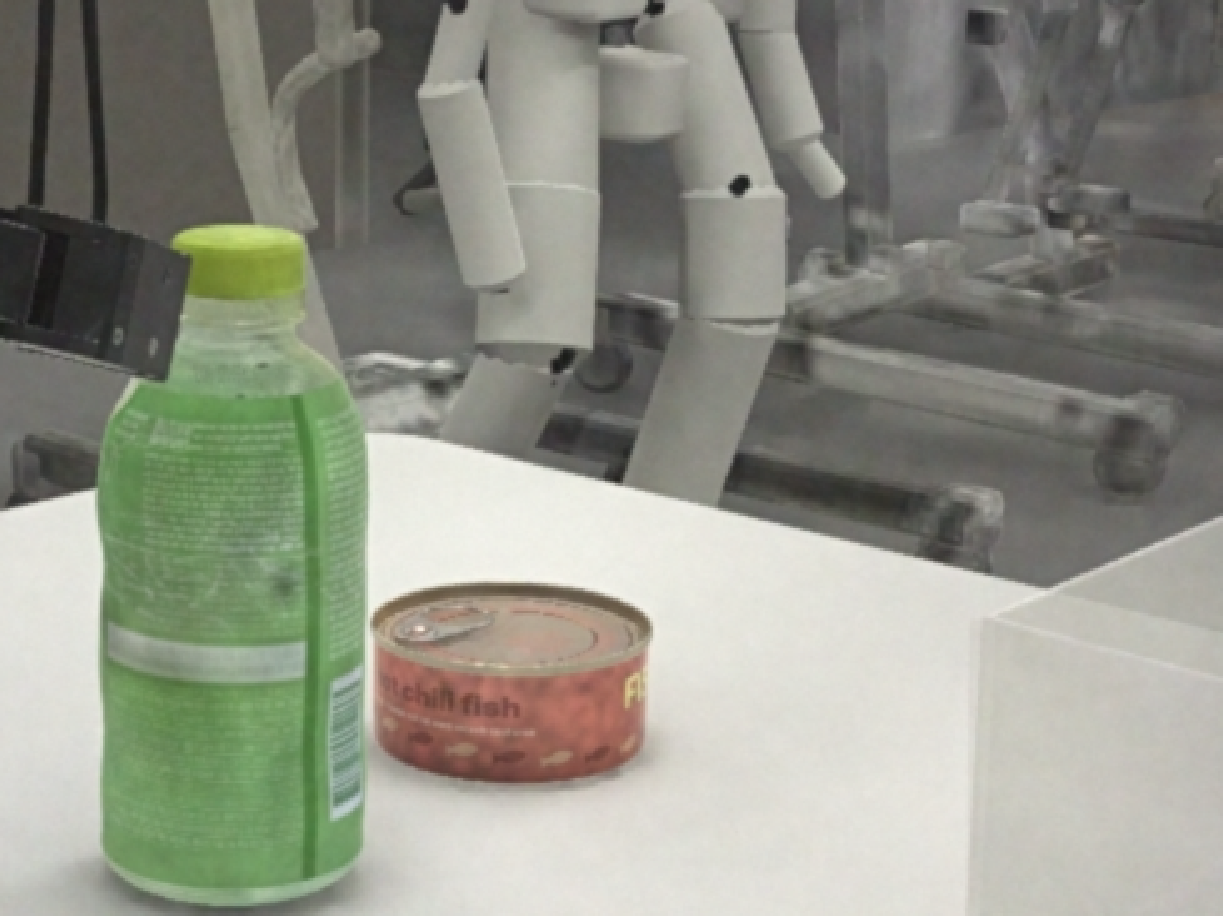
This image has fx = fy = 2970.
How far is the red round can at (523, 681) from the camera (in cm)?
78.0
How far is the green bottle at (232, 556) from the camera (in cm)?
68.2
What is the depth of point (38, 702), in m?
0.83
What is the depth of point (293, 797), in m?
0.68
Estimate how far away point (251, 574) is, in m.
0.66
